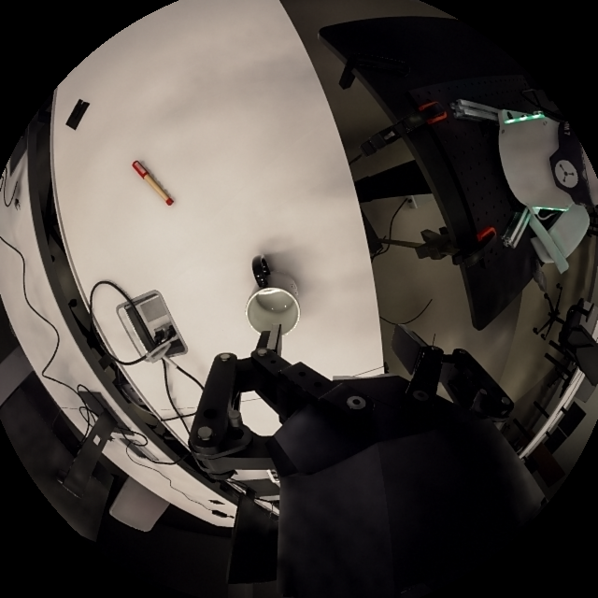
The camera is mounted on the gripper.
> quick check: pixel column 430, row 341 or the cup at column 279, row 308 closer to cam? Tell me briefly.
That would be the cup at column 279, row 308.
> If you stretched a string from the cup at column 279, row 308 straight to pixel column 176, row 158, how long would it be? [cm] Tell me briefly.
It comes to 35.4 cm.
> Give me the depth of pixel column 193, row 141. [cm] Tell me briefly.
29.9 cm, roughly.
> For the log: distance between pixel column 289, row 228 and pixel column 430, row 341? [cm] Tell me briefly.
Just about 146.4 cm.
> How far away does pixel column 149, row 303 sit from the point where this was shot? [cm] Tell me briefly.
Roughly 44.3 cm.
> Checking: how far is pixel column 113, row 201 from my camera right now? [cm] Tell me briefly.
Depth: 31.7 cm.
